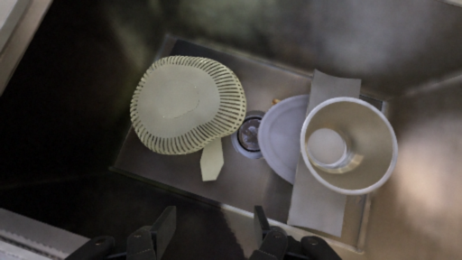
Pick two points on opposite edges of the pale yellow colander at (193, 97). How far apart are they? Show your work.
Real span ≈ 18.2 cm
Edges: (166, 154), (212, 60)
Span in the image = √((212 - 166)² + (154 - 60)²) = 105 px
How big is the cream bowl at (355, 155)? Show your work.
Real span ≈ 15.4 cm
Edges: (312, 110), (385, 182)
Span in the image = √((385 - 312)² + (182 - 110)²) = 103 px
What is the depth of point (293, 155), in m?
0.36
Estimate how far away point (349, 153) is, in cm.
32.5
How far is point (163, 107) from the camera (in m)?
0.26
